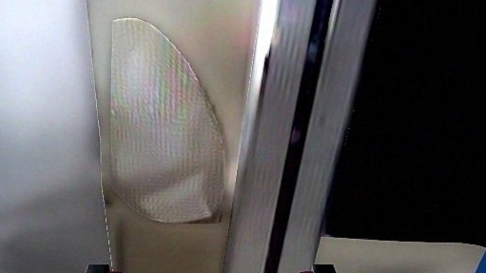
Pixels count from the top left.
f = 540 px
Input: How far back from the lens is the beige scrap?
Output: Approximately 400 millimeters.
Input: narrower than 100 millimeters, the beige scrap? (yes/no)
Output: Yes.
